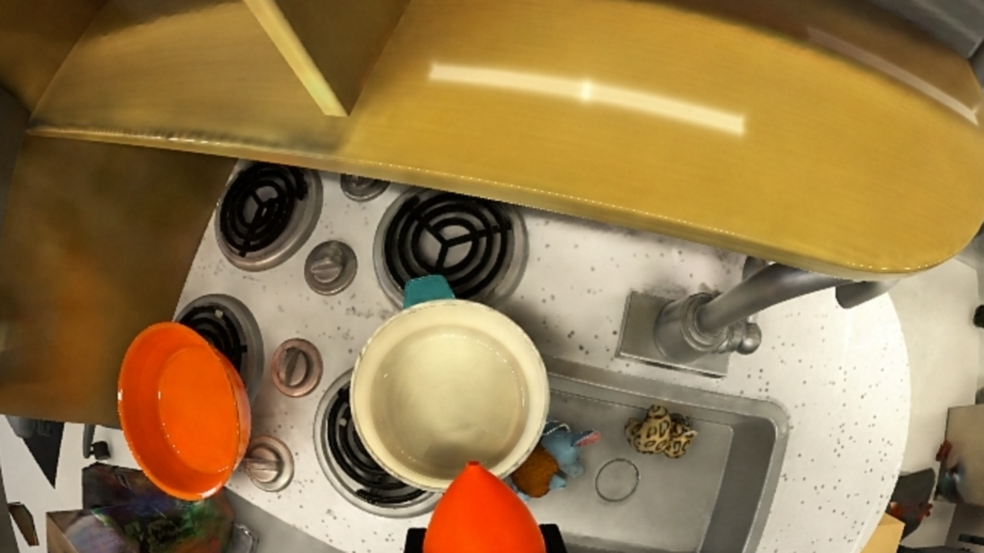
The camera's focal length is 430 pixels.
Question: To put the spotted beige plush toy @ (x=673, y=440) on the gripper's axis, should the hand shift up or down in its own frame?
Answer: down

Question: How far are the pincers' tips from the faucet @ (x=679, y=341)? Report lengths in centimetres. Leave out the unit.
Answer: 18.8

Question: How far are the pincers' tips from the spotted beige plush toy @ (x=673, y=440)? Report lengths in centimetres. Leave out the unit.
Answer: 26.2

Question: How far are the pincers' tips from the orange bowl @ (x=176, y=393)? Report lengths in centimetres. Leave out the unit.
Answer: 35.7

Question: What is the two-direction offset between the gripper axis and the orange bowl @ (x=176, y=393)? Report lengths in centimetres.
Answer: 28.3 to the left, then 3.6 down

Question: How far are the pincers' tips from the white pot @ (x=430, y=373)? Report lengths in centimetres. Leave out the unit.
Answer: 19.0

